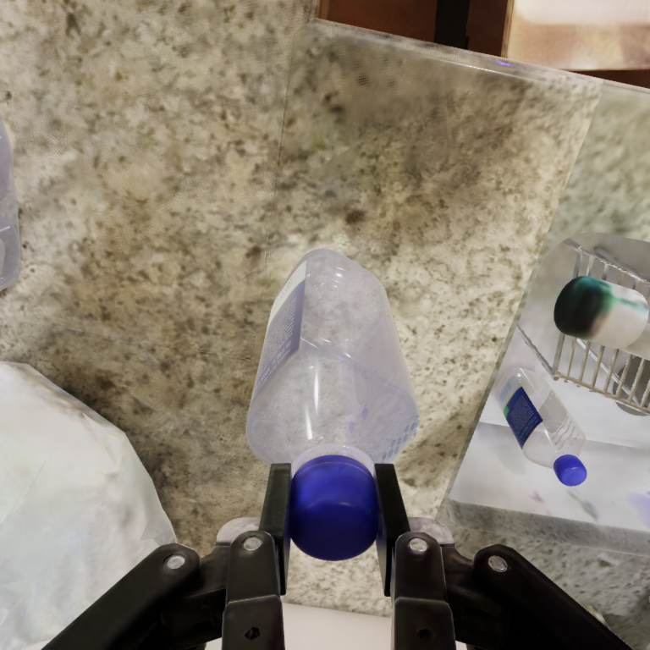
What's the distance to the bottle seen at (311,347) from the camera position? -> The estimated depth of the bottle seen at (311,347) from the camera is 18.4cm.
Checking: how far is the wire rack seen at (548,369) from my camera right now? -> From the lens, the wire rack seen at (548,369) is about 48.0cm away.
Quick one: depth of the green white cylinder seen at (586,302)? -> The distance from the camera to the green white cylinder seen at (586,302) is 38.2cm.
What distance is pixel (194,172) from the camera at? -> The depth of pixel (194,172) is 35.7cm.
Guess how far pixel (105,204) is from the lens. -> Pixel (105,204) has a depth from the camera of 36.9cm.
